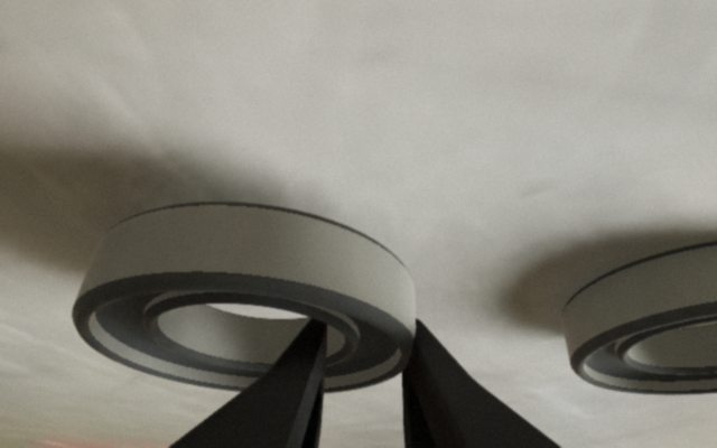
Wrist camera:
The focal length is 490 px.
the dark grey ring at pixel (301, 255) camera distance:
0.084 m
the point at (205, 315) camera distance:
0.128 m
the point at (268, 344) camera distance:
0.132 m
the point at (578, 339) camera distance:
0.132 m
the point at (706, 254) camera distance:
0.111 m
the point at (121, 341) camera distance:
0.116 m
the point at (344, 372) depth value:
0.133 m
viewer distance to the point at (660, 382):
0.160 m
